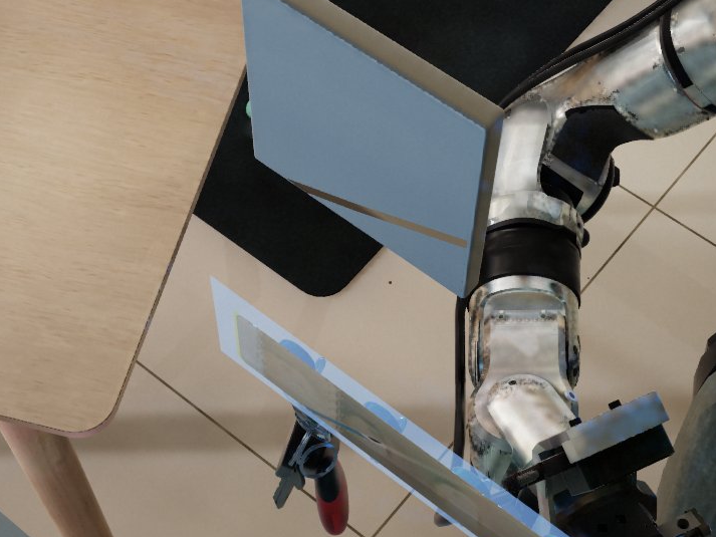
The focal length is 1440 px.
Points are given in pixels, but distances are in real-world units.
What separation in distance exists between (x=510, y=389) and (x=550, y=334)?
0.044 meters

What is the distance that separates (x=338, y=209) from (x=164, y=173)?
574 mm

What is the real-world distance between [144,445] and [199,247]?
11.24 inches

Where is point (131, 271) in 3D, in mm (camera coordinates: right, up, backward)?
(-152, -2, -968)

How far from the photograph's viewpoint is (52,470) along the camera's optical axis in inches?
46.21

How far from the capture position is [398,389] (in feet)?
5.811

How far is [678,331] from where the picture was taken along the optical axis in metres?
1.819

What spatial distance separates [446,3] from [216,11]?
1.051m

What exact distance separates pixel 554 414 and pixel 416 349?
3.542 ft

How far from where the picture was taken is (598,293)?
1.846 meters

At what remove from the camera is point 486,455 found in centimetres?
73.6

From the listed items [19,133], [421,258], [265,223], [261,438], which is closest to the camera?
[421,258]

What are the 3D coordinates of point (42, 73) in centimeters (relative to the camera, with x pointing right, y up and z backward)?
(-23.1, 14.3, -105.5)

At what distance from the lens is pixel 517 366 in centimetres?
75.5

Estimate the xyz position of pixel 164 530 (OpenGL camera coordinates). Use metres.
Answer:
(-0.225, -0.304, -1.673)

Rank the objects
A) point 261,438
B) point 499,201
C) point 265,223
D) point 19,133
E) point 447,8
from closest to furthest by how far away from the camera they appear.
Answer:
point 499,201, point 19,133, point 261,438, point 265,223, point 447,8

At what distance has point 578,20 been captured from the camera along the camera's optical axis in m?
2.080

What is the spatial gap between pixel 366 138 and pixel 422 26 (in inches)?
66.58

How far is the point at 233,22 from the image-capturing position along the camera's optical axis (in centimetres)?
108.3

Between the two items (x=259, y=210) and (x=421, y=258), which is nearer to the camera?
(x=421, y=258)

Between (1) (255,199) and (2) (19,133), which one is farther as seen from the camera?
(1) (255,199)

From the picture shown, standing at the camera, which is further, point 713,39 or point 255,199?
point 255,199

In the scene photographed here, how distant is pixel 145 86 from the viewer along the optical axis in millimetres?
1050
